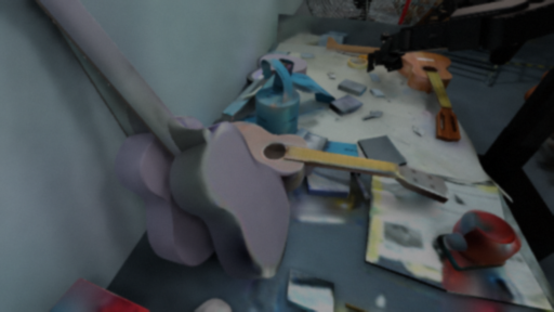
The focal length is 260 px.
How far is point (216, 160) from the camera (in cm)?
38.3
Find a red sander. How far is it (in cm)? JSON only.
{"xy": [495, 246], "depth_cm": 45.7}
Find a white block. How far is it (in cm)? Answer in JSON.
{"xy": [321, 294], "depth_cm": 47.1}
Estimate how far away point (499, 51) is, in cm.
119.2
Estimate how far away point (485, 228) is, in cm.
48.0
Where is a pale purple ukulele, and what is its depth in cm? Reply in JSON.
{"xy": [238, 224], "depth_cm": 39.6}
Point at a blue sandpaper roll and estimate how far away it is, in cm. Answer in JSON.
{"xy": [275, 103], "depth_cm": 73.3}
